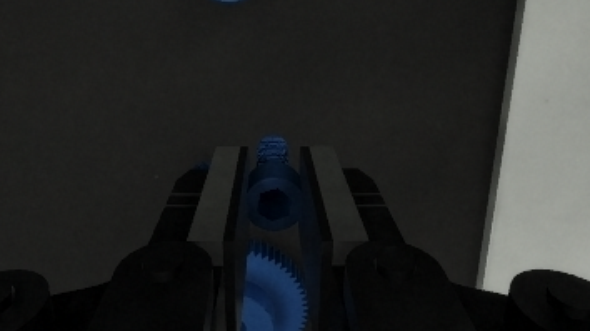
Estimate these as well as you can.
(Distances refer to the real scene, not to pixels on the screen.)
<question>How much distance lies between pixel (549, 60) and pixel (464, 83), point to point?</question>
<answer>About 0.030 metres</answer>
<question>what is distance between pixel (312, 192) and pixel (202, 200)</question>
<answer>About 0.018 metres</answer>
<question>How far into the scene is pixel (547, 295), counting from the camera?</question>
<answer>About 0.055 metres</answer>
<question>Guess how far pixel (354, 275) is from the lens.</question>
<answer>About 0.058 metres</answer>
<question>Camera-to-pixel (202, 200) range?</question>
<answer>About 0.075 metres</answer>
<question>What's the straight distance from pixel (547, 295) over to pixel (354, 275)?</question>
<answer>About 0.021 metres</answer>
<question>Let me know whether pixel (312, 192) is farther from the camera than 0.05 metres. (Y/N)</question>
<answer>Y</answer>
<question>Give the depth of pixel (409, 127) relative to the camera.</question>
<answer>About 0.186 metres</answer>
